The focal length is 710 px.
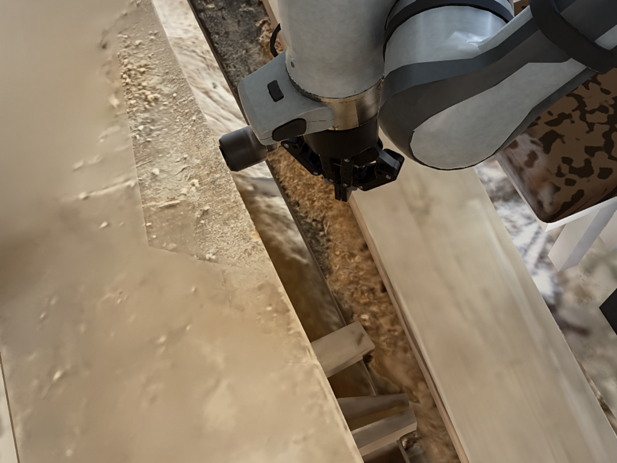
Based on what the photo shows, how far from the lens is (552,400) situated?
2.540ft

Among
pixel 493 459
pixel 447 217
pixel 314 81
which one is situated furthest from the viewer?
pixel 447 217

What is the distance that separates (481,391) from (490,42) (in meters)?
0.457

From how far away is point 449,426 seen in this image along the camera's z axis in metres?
0.798

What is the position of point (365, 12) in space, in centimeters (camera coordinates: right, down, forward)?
(4.1, -15.6, 50.6)

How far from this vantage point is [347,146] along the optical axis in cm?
65.3

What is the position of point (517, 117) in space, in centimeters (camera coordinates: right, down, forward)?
(13.8, -7.5, 46.8)

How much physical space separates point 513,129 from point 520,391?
0.402 m

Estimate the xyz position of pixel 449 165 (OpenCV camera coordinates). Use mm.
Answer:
(100, -47, 503)

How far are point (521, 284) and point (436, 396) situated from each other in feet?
0.541

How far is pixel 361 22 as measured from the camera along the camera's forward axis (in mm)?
512

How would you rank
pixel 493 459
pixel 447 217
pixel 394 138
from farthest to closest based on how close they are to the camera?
pixel 447 217 → pixel 493 459 → pixel 394 138

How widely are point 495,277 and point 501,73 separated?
439 mm

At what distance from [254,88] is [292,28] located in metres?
0.100

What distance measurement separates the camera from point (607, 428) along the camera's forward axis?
2.486ft

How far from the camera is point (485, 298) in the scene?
0.829 m

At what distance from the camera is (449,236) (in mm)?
865

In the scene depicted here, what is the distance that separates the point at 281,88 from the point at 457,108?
195mm

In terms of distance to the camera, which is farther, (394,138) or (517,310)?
(517,310)

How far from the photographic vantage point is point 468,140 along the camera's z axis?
1.562 feet

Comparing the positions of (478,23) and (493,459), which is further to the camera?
(493,459)

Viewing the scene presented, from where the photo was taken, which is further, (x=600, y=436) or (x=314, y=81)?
(x=600, y=436)

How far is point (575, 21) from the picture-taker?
0.407 meters
